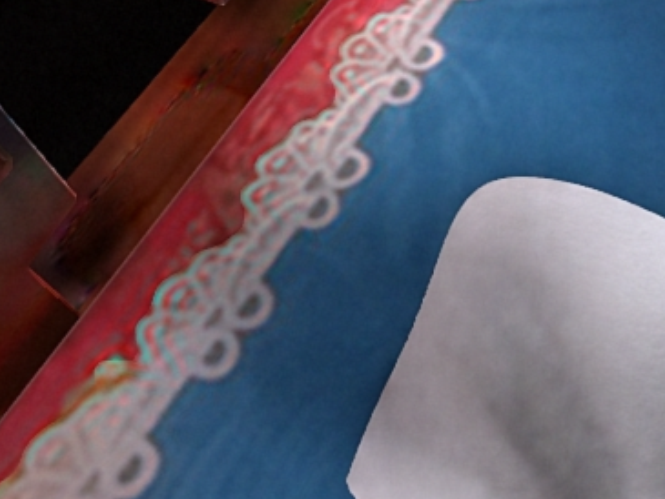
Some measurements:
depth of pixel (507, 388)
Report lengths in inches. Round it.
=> 8
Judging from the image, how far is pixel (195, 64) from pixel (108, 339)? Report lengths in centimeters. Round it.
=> 13
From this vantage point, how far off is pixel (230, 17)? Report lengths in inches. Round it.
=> 12
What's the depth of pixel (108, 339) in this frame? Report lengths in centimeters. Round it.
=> 22
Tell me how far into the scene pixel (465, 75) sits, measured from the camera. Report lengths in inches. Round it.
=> 10
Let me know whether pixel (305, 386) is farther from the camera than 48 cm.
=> no
